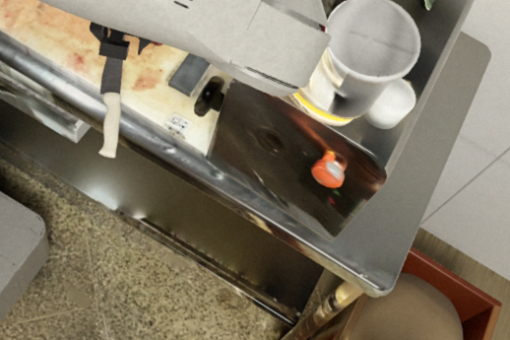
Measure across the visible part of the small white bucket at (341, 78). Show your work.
True size ≈ 15.9 cm
Edge pixels: (314, 97), (403, 8)
Apparent size = sqrt((403 - 314)^2 + (97 - 8)^2) = 126 px
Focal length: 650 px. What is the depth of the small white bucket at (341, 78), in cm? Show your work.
Depth = focal length * true size / apparent size = 650 * 15.9 / 126 = 82.0 cm
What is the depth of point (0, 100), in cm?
186.3
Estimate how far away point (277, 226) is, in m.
1.15
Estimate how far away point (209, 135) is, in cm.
118.7
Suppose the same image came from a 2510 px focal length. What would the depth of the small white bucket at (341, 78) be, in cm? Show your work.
Depth = focal length * true size / apparent size = 2510 * 15.9 / 126 = 316.7 cm
